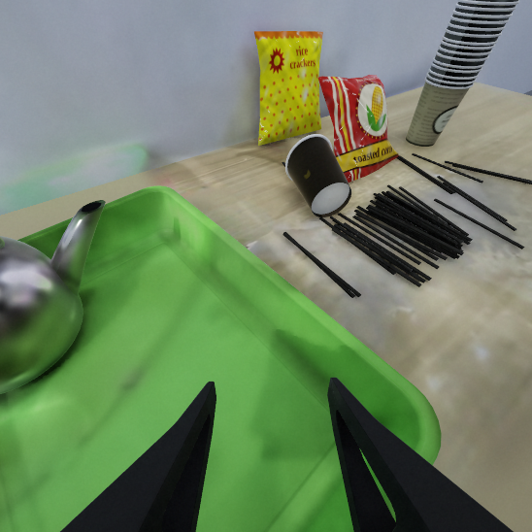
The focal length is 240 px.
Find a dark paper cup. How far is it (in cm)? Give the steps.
Position in the image: (310, 153)
Opposite edges: (299, 140), (336, 213)
Span in pixels = sqrt((336 - 299)^2 + (213 - 140)^2) = 82 px
Real span ≈ 10.7 cm
Depth = focal length * real span / span in pixels = 240 * 10.7 / 82 = 31.3 cm
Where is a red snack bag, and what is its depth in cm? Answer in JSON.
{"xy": [355, 118], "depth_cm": 34.7}
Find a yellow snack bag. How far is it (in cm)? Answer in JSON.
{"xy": [290, 79], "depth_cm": 39.7}
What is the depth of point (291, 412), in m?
0.185
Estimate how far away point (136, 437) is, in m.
0.176
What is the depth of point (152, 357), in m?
0.211
